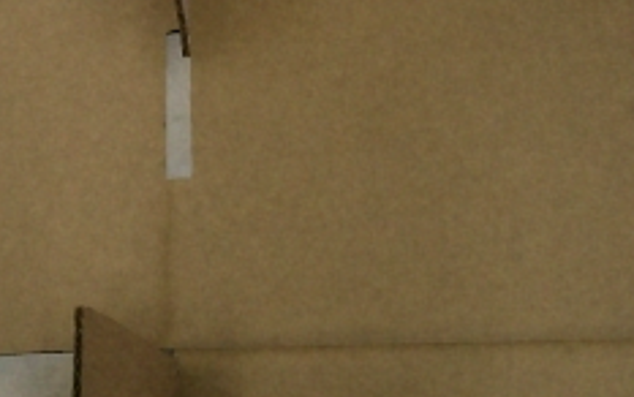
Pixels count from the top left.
the depth at the surface at (72, 112), in millimeters? Answer in a sentence.
The photo places the surface at (72, 112) at a depth of 178 mm.
What depth does the camera see the surface at (450, 161) at, in millimeters? Answer in a sentence.
In this image, the depth of the surface at (450, 161) is roughly 180 mm.
What's the camera's distance to the surface at (412, 300), in millimeters? Use a full sentence.
The distance between the camera and the surface at (412, 300) comes out to 169 mm.
Distance, the surface at (295, 142) to the surface at (72, 112), in millimeters? Answer in a sentence.
The direct distance between the surface at (295, 142) and the surface at (72, 112) works out to 40 mm.
Depth of the surface at (96, 286) from the viewer, in millimeters? Answer in a sentence.
Seen from the camera, the surface at (96, 286) lies at a depth of 166 mm.
Where along the depth axis is the surface at (295, 142), counting from the camera, in millimeters? Answer in a sentence.
Measured from the camera, the surface at (295, 142) is 179 mm away.
